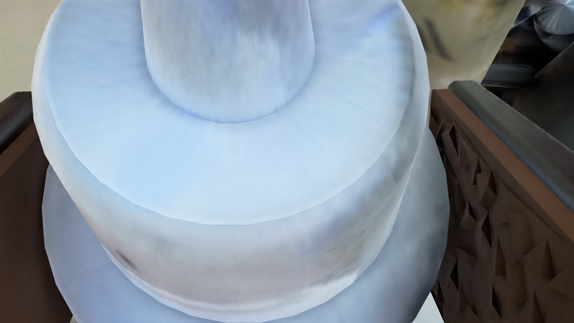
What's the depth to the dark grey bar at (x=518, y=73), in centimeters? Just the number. 23.7
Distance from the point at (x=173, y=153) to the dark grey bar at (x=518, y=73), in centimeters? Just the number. 21.6
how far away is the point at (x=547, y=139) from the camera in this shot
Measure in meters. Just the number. 0.063
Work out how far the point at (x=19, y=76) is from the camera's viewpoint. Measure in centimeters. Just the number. 23.2
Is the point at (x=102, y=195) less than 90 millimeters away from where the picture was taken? yes
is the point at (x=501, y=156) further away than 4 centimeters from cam yes
